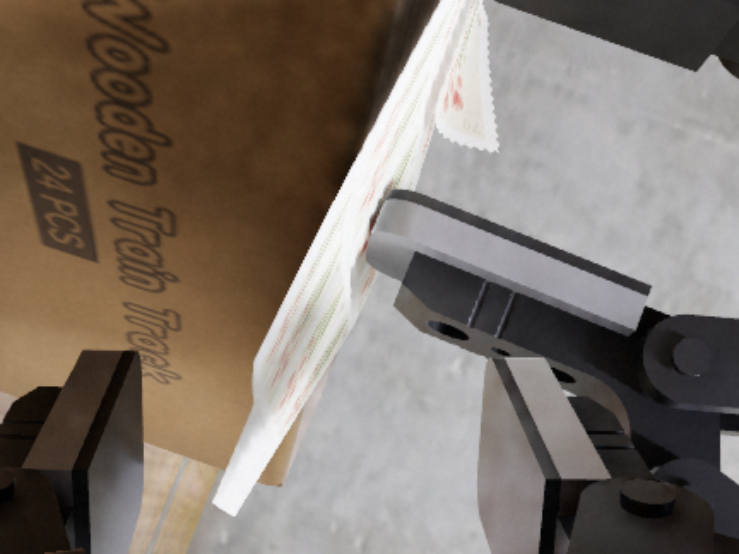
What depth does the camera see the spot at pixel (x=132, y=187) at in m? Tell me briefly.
0.173m.
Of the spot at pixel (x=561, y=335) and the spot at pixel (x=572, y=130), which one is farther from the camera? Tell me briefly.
Farther: the spot at pixel (x=572, y=130)
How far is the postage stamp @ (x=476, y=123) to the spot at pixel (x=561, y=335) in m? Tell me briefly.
Close to 0.038m.
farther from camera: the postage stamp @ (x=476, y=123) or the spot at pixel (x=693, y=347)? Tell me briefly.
My answer is the postage stamp @ (x=476, y=123).
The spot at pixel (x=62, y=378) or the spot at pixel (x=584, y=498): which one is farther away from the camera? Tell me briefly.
It would be the spot at pixel (x=62, y=378).
